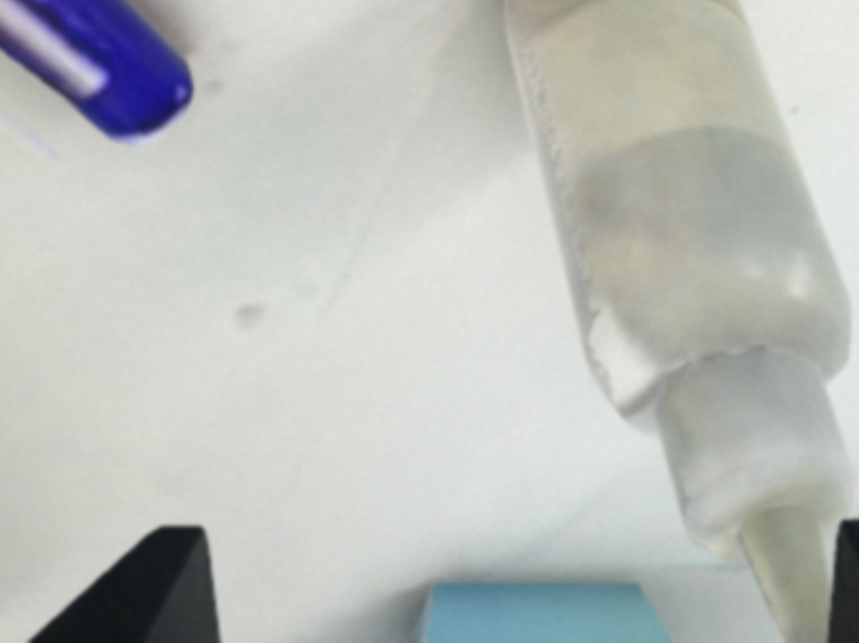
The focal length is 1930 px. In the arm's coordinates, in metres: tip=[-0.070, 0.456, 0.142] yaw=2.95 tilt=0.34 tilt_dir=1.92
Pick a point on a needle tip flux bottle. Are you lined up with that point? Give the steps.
Needle tip flux bottle: pixel (694, 131)
Going straight down, the gripper lands: above the picture
Gap right in the picture ≈ 0.041 m
Gap up in the picture ≈ -0.071 m
Picture right, in the arm's axes = (cos(yaw), sin(yaw)) = (cos(2.95), sin(2.95)) = (-0.982, 0.190)
Picture up, in the arm's axes = (-sin(yaw), cos(yaw)) = (-0.190, -0.982)
Move = gap right × picture right + gap up × picture up = 0.041 × (-0.982, 0.190) + (-0.071) × (-0.190, -0.982) = (-0.027, 0.078) m
New position = tip + move = (-0.070, 0.456) + (-0.027, 0.078) = (-0.097, 0.534) m
Distance to move = √((-0.027)² + 0.078²) = 0.083 m
Lined up (within 0.02 m)? 0.083 ≥ 0.02, so no
